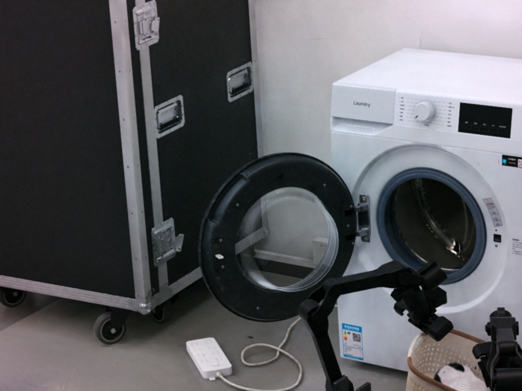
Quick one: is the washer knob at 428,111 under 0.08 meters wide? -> Yep
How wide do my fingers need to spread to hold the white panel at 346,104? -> 0.10 meters
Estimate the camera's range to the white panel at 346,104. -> 4.58 meters
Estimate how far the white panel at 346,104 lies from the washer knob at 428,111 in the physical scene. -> 0.27 meters
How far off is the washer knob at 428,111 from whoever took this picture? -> 4.41 meters
